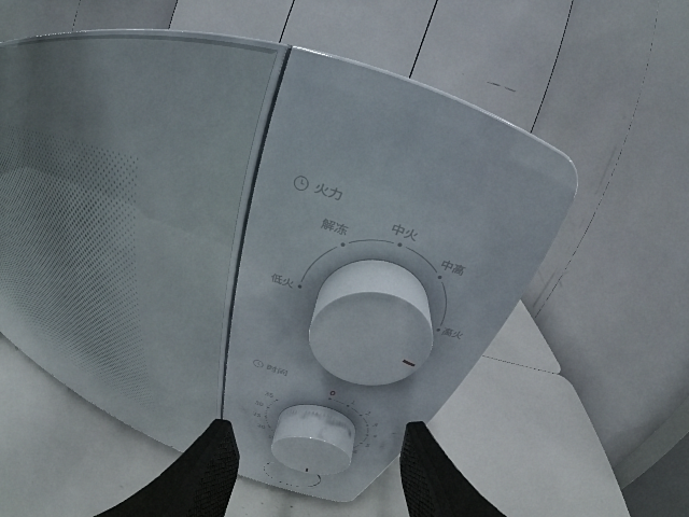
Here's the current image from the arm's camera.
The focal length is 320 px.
Operator: How far would I have to move to get from pixel [134, 79] to pixel [211, 92] in a straight line (cm)?
Robot: 3.2 centimeters
Operator: Next, the distance between pixel [120, 170] and pixel [226, 263]. Report lengths in cm.
Robot: 5.3 centimeters
Operator: Which is at a greater distance from the camera, pixel [305, 491] or pixel [120, 170]?
Robot: Pixel [305, 491]
Operator: Ranking pixel [186, 478] and pixel [226, 263] by distance from the camera, which comes out farther?
Robot: Pixel [226, 263]
Operator: depth from camera for pixel [211, 92]
Report lengths in cm.
Robot: 7.9 centimeters
Operator: What depth does the camera see pixel [415, 502] at (cm)?
Robot: 7.6 centimeters
Operator: Range to pixel [134, 79] (cm)?
Robot: 7.7 centimeters
